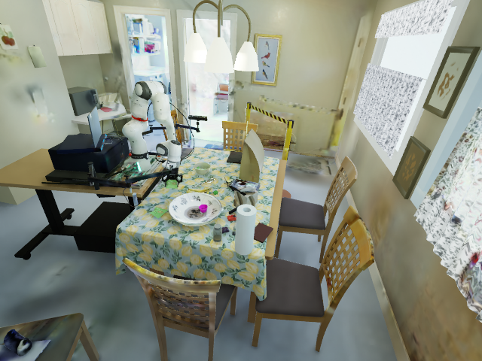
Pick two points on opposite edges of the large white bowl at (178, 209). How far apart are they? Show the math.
Physical size ≈ 33.6 cm
Edge pixels: (168, 209), (221, 209)
Size in the image = 221 − 168 = 53 px
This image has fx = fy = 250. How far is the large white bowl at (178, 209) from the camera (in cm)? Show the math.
Depth = focal length × physical size ÷ size in the image = 250 × 33.6 ÷ 53 = 158.5 cm
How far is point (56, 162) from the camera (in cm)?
180.2
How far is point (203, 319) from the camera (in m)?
1.245
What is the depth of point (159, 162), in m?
2.107
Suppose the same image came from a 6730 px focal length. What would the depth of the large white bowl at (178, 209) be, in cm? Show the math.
Depth = focal length × physical size ÷ size in the image = 6730 × 33.6 ÷ 53 = 4266.6 cm
